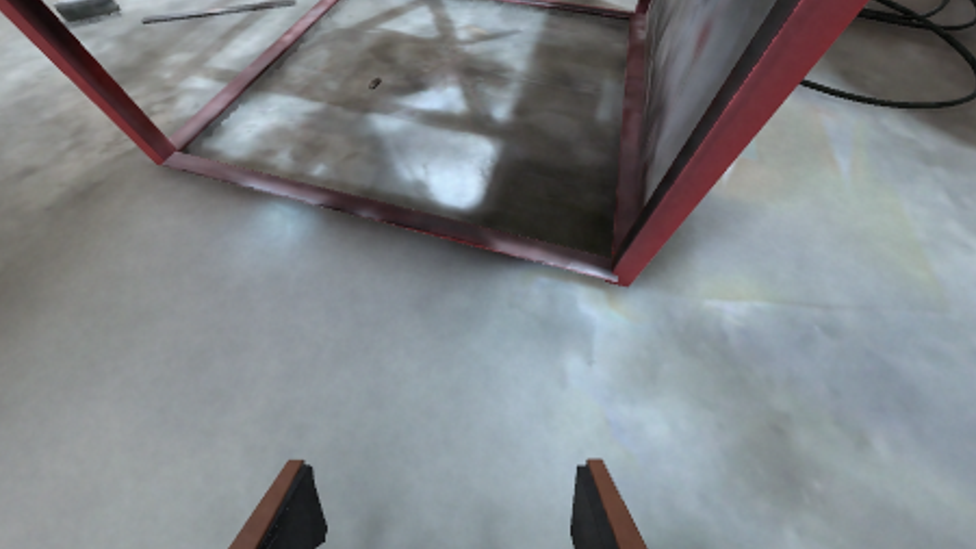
Relative to the end effector, pixel x=612, y=313 falls on the right.
Relative to the end effector, pixel x=899, y=534 falls on the right.
Relative to the end effector, pixel x=278, y=400 falls on the left.
The camera is separated from pixel x=278, y=400 by 0.306 m.
